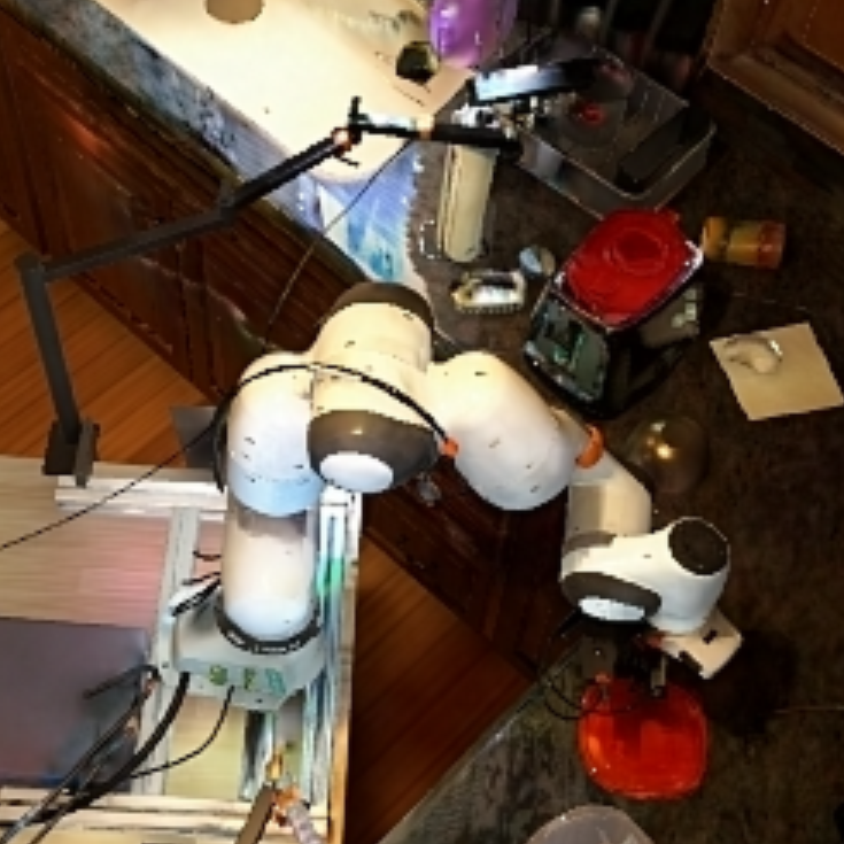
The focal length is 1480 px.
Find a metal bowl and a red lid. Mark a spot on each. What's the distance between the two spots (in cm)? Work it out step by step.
Metal bowl: pixel (687, 449), depth: about 202.4 cm
Red lid: pixel (642, 270), depth: about 201.3 cm
Offset across the image: about 25.2 cm
Depth offset = 202.4 - 201.3 = 1.1 cm
Distance = sqrt(offset across the image^2 + depth offset^2) = sqrt(25.2^2 + 1.1^2) = 25.2 cm
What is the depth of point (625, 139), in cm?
234.6
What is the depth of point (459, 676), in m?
2.878
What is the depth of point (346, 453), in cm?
134.3
